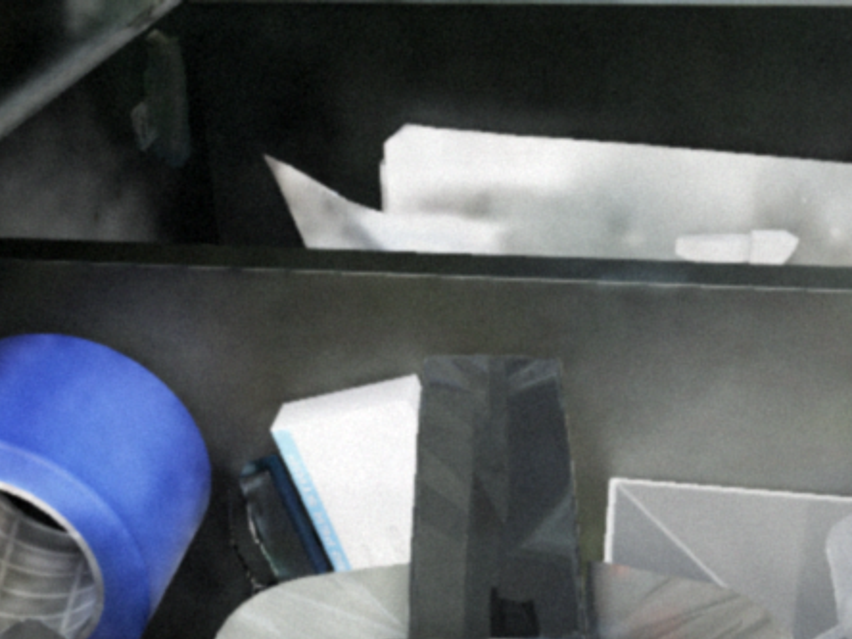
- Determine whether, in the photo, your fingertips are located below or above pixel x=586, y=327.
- below
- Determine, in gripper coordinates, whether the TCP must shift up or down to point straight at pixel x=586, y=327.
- down
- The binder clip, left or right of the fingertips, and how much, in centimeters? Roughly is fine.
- left by 7 cm
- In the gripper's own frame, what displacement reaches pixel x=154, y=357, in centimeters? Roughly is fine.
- left by 12 cm, down by 16 cm and forward by 33 cm
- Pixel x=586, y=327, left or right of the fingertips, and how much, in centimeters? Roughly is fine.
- right by 4 cm
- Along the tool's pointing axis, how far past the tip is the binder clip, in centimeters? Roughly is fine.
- 32 cm
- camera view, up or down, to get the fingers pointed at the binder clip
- down
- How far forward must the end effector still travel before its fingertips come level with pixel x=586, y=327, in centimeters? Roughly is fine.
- 31 cm
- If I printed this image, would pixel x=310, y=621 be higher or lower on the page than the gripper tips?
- lower
